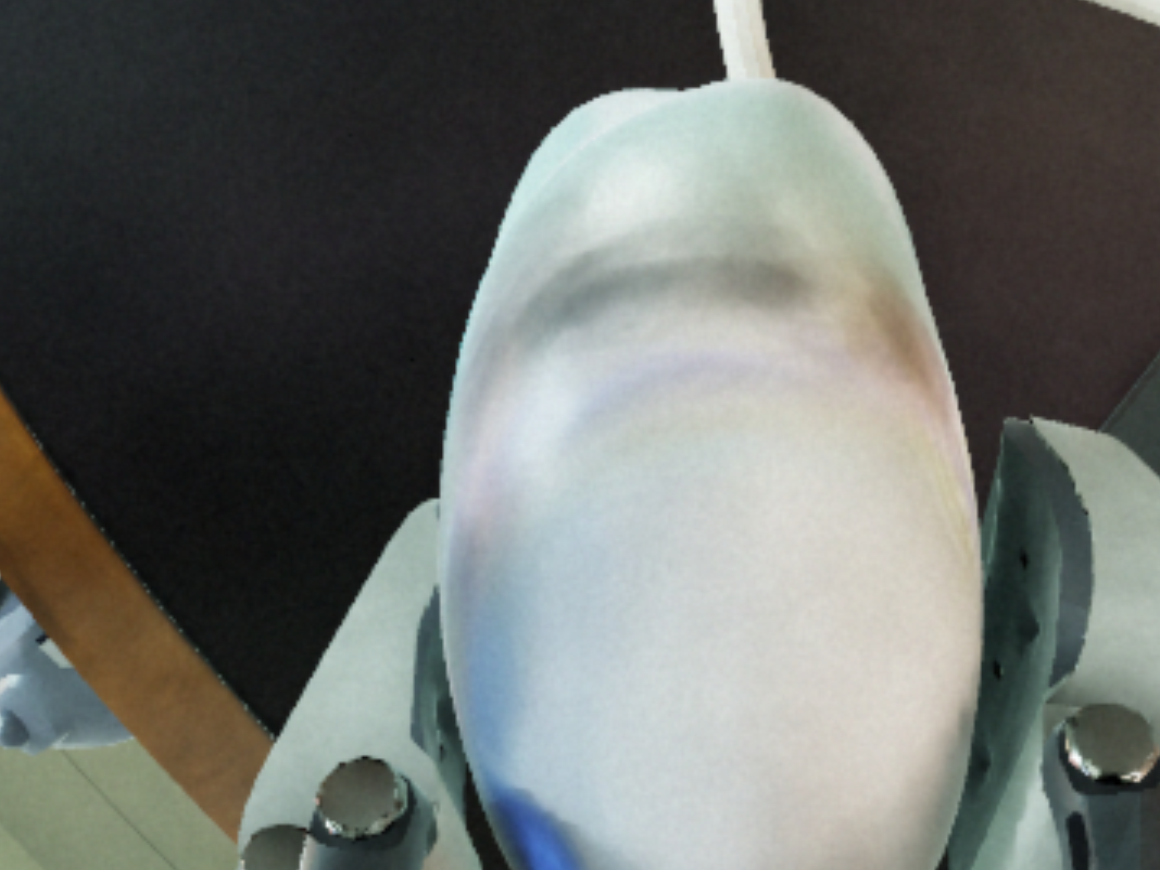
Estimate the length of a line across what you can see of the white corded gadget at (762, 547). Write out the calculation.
Real span ≈ 4.4 cm
Edge pixels: (437, 569), (976, 533)
Span in pixels = √((976 - 437)² + (569 - 533)²) = 540 px
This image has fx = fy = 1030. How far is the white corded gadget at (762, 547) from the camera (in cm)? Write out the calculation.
Distance from the camera = focal length × real span / span in pixels = 1030 × 4.4 / 540 = 8.4 cm
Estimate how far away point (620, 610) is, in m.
0.072
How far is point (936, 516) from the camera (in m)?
0.079
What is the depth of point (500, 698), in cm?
7.9
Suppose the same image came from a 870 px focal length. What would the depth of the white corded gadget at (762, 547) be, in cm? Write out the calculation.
Distance from the camera = focal length × real span / span in pixels = 870 × 4.4 / 540 = 7.1 cm
